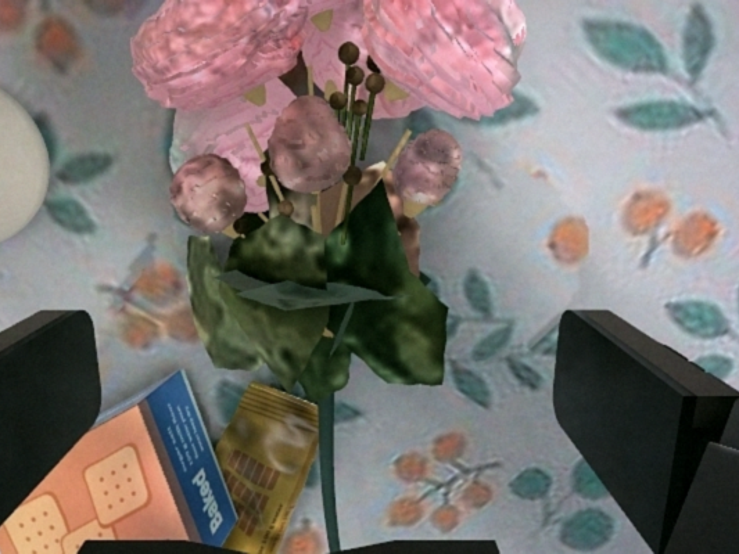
Q1. Of the two, the point at [473, 478] and the pink flower bouquet located at [294, 276], which one is farther back?
A1. the point at [473, 478]

Q2. Of the point at [296, 423] and the point at [54, 317], which lies nearer to the camera?
A2. the point at [54, 317]

Q3. Need depth of the point at [602, 147] from the camera.
A3. 10.6 inches

Q4. Please determine how far apart the point at [602, 147] and the pink flower bouquet located at [294, 276] are.
A4. 6.7 inches

Q5. Say the depth of the point at [94, 351].
A5. 3.9 inches

